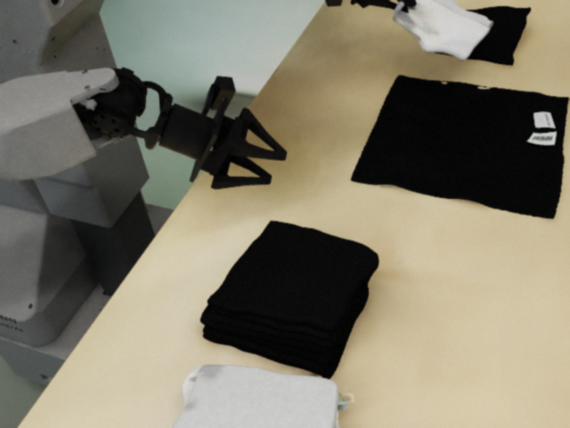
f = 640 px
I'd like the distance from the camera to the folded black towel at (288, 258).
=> 823 millimetres
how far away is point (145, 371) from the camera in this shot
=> 827 millimetres
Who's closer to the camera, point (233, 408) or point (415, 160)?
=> point (233, 408)
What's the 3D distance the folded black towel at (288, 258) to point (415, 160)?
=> 349 millimetres
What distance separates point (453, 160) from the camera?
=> 1051 millimetres
